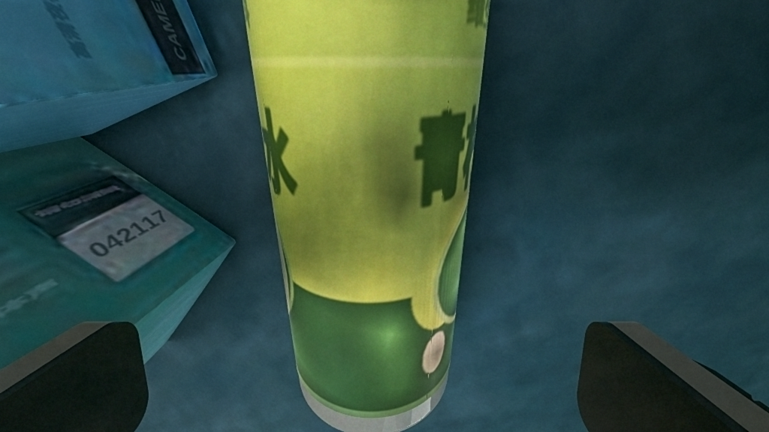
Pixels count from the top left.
Along the tool's pointing axis, how far past the tip is the surface at (513, 81) (cm)? Answer: 6.1
How much should the hand move in the plane perpendicular to the gripper's axis to point right at the surface at (708, 62) (cm)? Positive means right and up. Answer: [10.8, 6.7]
How far does the hand need to go straight ahead to be even with the surface at (717, 359) (cm)? Answer: 7.1
How far forward along the gripper's axis does the surface at (708, 62) sit relative to the gripper's fingertips (cm)? Answer: 5.2
up or down in the cam view to aim at the surface at (717, 359) Answer: down
Relative to the claw's center line in the wrist camera, how far up or down is the surface at (513, 81) (cm)? Count up as positive. Answer: 6.3
The gripper must shift which way to line up with the surface at (513, 81), left or right? Answer: right
Need the left-right offset of the surface at (717, 359) wrt the fingertips. Measure in cm. Count right as positive. Answer: 15.5
